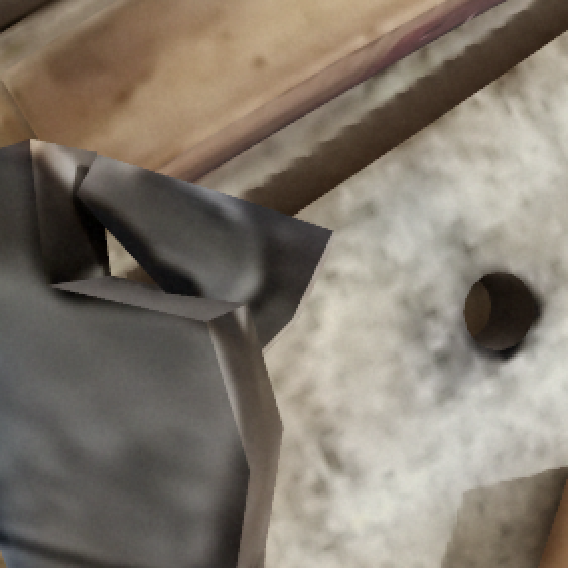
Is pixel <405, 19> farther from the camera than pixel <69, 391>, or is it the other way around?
pixel <405, 19>

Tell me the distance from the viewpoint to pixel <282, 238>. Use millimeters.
77 millimetres

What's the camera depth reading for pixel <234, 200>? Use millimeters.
75 millimetres

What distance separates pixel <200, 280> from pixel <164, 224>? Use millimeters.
8 millimetres

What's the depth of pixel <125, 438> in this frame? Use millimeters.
64 millimetres

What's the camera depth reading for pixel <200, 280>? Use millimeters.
74 millimetres

